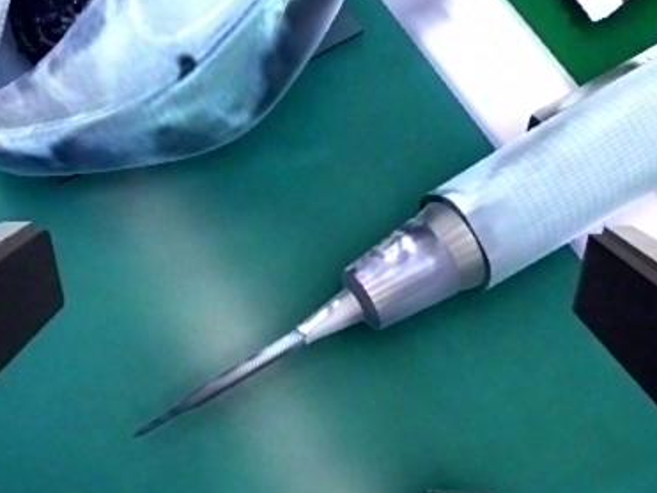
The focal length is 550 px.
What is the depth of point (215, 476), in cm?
16.5
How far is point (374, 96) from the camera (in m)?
0.20
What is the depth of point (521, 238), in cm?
15.9
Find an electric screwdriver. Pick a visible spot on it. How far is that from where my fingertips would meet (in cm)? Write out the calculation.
Where the fingertips would meet: at (316, 268), depth ≈ 8.1 cm
Electric screwdriver: at (606, 160), depth ≈ 16.3 cm
Forward = object depth − fingertip depth = 16.3 − 8.1 = 8.2 cm
Right of the fingertips ≈ 8.6 cm
Down from the fingertips ≈ -3.7 cm
Straight-line distance = √(forward² + right² + down²) = √(8.2² + 8.6² + (-3.7)²) = 12.4 cm
